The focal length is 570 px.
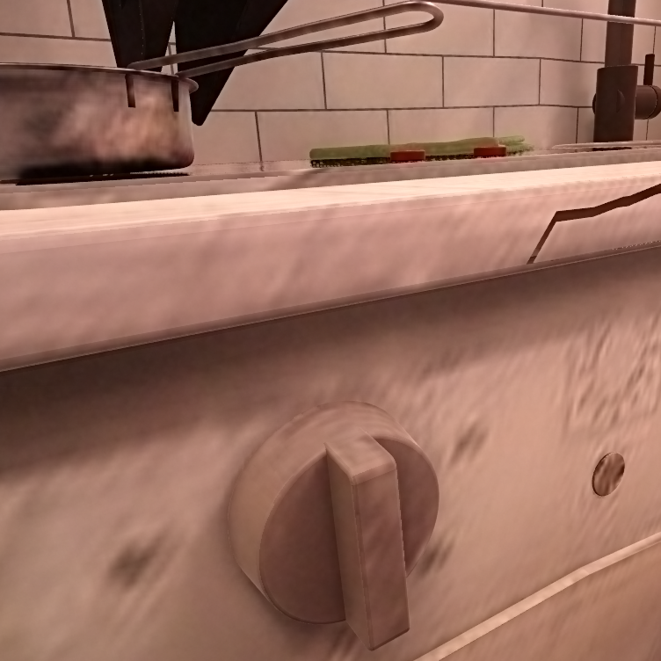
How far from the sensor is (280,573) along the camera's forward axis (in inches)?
4.07

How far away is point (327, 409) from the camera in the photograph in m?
0.112

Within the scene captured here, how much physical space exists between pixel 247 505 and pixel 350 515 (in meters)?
0.019

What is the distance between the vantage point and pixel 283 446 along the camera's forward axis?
0.347 ft

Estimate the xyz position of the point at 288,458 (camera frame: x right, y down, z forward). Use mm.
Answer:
(-7, 23, 103)

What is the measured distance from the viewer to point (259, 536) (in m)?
0.100

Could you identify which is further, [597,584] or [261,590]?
[597,584]

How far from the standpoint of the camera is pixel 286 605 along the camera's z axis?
0.106 metres

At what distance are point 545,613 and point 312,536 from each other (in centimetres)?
9.5

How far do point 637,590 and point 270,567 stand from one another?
14.2cm

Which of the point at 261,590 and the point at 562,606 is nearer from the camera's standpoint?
the point at 261,590

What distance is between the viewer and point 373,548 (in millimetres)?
99

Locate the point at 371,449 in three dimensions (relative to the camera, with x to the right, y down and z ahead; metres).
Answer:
(0.007, 0.020, 0.100)

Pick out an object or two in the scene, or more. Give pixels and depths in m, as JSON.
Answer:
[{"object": "oven knob", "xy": [323, 507], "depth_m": 0.104}]

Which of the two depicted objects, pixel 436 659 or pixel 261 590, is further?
pixel 436 659

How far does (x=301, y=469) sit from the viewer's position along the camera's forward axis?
10.0 centimetres

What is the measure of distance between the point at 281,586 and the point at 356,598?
1.4 centimetres

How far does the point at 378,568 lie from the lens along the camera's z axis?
0.331ft
